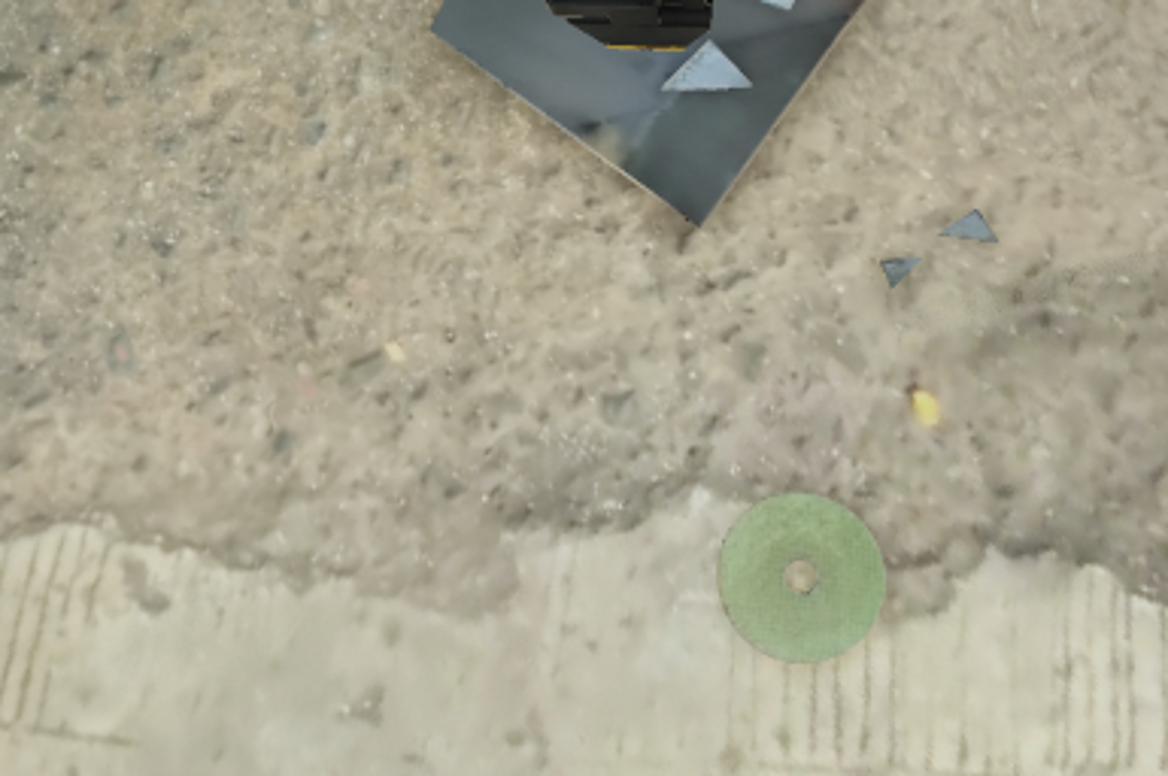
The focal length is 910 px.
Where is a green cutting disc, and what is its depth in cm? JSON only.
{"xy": [747, 556], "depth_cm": 43.7}
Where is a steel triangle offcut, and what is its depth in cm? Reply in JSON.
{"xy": [714, 68], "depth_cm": 44.3}
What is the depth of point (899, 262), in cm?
44.5
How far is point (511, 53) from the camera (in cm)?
45.2
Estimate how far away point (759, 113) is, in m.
0.443
